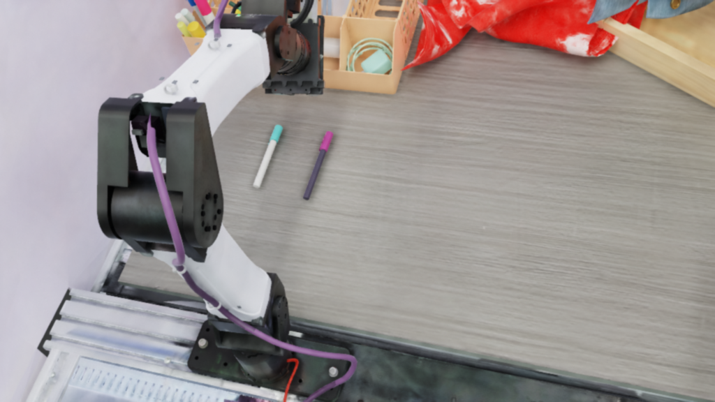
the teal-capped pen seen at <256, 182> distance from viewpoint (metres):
1.22
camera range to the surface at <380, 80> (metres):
1.26
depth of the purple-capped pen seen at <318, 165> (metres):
1.22
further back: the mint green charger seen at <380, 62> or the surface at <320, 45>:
mint green charger seen at <380, 62>
